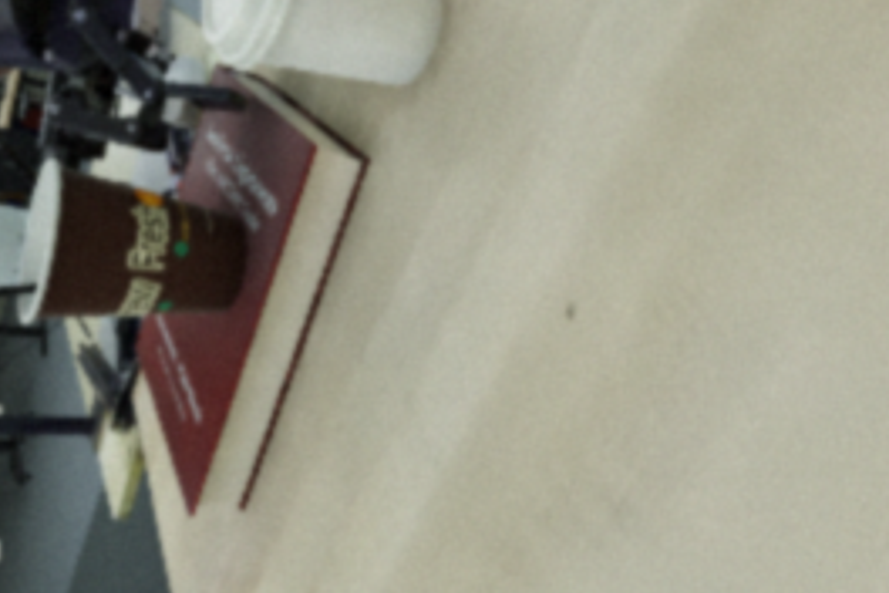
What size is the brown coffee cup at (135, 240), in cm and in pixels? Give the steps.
Actual size ~ 12.9 cm
Opposite edges: (23, 240), (244, 240)
Apparent size = 244 - 23 = 221 px
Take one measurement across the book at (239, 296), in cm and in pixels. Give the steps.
Actual size ~ 25.9 cm
Opposite edges: (182, 498), (295, 101)
Apparent size = sqrt((295 - 182)**2 + (498 - 101)**2) = 413 px
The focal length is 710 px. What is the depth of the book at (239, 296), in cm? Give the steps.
Depth = focal length * actual size / apparent size = 710 * 25.9 / 413 = 44.5 cm
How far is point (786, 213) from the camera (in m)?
0.196
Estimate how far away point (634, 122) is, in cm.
24.4
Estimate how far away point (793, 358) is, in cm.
18.9
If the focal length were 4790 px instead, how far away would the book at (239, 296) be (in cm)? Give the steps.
Depth = focal length * actual size / apparent size = 4790 * 25.9 / 413 = 300.4 cm
